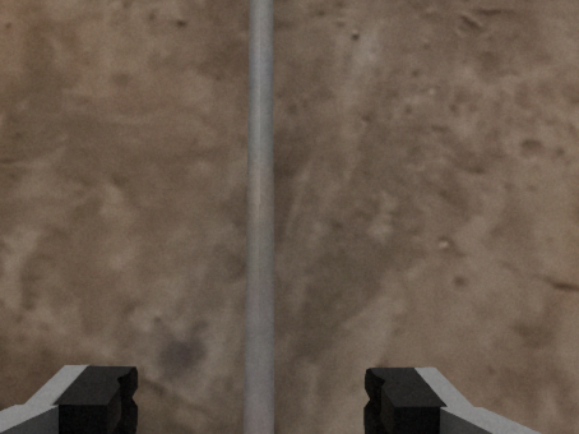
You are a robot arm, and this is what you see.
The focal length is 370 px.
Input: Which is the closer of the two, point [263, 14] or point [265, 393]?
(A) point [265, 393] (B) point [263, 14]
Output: A
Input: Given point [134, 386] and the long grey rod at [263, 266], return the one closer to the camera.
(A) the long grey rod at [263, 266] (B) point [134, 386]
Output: B
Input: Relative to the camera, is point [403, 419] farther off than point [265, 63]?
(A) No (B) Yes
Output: A
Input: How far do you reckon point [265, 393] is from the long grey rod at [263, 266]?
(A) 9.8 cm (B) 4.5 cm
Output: B
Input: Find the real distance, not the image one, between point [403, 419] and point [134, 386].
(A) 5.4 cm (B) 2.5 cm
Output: A
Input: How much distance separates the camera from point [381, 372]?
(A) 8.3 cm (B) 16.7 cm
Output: A
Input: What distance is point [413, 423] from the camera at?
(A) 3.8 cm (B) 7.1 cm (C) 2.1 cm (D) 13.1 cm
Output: B
